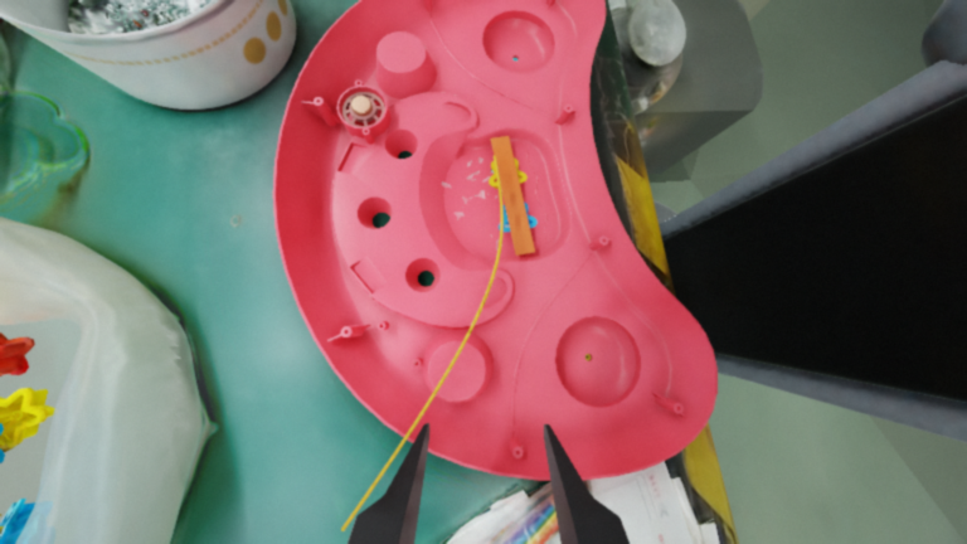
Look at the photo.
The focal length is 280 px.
fingertips to the spot at (304, 204) (centimetres): 16.4
TCP to the red tray at (644, 372) along tool axis (centimetres): 6.0
TCP approach offset of the spot at (363, 256) (centimetres): 8.5
required lateral move for the red tray at (644, 372): right
